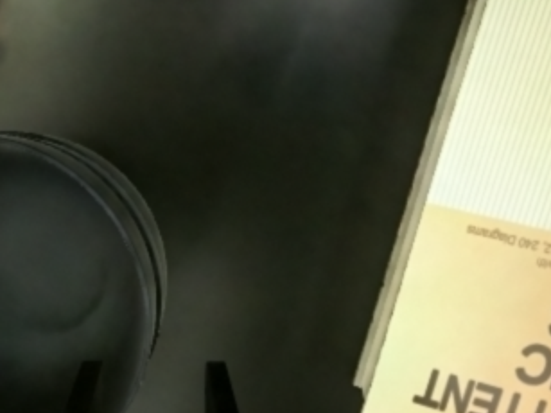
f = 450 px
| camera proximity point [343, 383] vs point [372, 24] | point [372, 24] |
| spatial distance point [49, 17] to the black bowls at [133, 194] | 14 centimetres |
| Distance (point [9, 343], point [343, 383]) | 22 centimetres |
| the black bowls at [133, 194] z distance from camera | 23 centimetres |
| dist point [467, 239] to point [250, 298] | 13 centimetres |
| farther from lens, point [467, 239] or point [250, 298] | point [250, 298] |
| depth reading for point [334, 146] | 29 centimetres |
